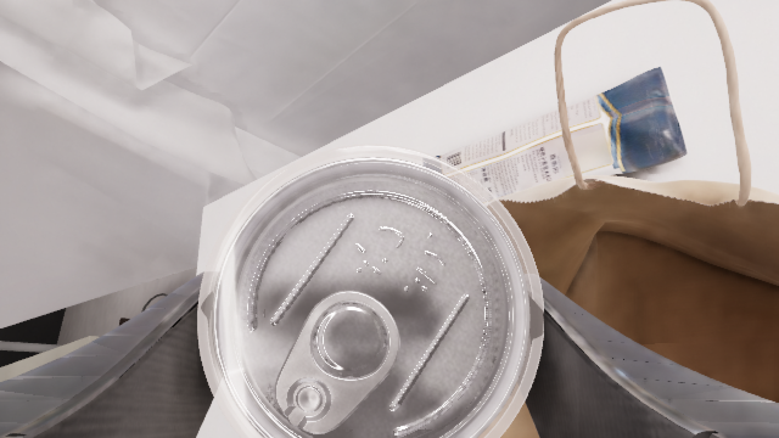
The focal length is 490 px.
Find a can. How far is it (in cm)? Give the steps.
Location: (363, 348)
Opposite edges: (199, 290), (541, 290)
Apparent size = 541 - 199 = 342 px
Physical size ~ 7.2 cm
Depth = focal length * physical size / apparent size = 490 * 7.2 / 342 = 10.3 cm
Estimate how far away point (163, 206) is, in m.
1.096
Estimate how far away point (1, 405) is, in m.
0.064
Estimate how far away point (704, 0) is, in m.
0.171
